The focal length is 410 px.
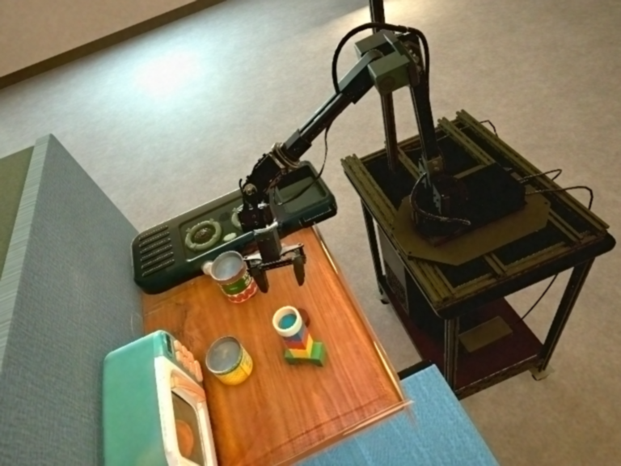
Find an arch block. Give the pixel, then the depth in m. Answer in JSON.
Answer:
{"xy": [317, 353], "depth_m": 0.675}

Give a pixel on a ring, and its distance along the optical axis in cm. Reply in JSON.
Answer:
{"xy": [289, 332], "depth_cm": 59.8}

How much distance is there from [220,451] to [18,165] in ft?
2.096

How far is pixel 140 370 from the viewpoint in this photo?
23.20 inches

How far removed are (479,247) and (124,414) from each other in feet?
2.043

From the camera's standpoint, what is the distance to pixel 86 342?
0.621m

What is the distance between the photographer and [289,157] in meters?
0.595

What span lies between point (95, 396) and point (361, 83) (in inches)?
22.46

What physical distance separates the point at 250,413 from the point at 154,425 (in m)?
0.177

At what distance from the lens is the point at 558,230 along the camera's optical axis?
76.0 cm

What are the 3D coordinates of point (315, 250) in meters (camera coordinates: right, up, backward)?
(0.011, -0.036, -0.862)

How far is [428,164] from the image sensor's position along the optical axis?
0.662 meters

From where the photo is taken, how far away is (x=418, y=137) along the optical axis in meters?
1.040

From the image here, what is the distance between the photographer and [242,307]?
80.9 centimetres

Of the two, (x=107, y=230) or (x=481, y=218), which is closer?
(x=481, y=218)

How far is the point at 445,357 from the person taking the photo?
3.038ft

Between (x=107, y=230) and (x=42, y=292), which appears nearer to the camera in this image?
(x=42, y=292)

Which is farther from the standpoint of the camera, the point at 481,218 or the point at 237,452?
the point at 481,218

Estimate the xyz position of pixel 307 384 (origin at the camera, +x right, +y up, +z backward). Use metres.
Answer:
(-0.005, -0.250, -0.676)
